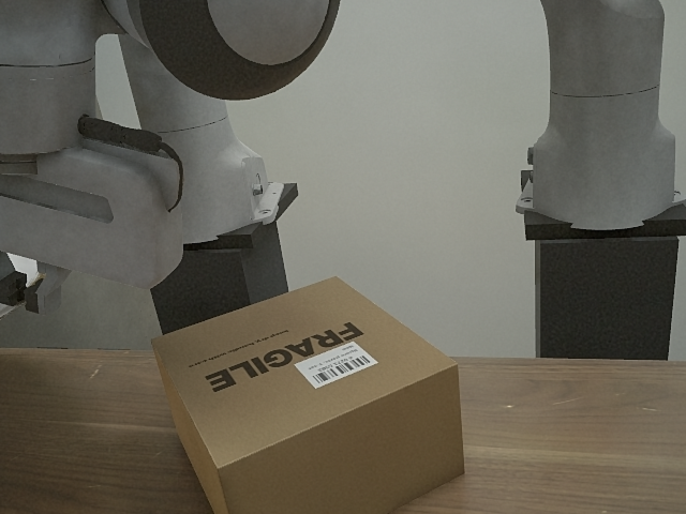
the brown cardboard packing box seen at (294, 403) distance from the surface at (628, 108) - 48.9 centimetres
range the surface at (190, 85) to the surface at (634, 308) - 58.9 centimetres
the surface at (495, 441) to the surface at (579, 444) straight line - 5.3 centimetres
the surface at (579, 444) depth - 41.3 centimetres
